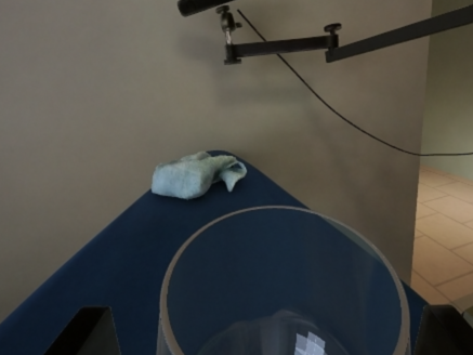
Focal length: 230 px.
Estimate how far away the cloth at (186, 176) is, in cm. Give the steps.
Real size ≈ 14.6 cm
Endpoints: (152, 183), (244, 166)
Size in the image = √((244 - 152)² + (183 - 166)²) = 94 px
Depth = focal length · real size / size in the image = 230 · 14.6 / 94 = 35.7 cm
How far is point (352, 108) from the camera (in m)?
0.70
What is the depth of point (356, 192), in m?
0.78
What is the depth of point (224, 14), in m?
0.46
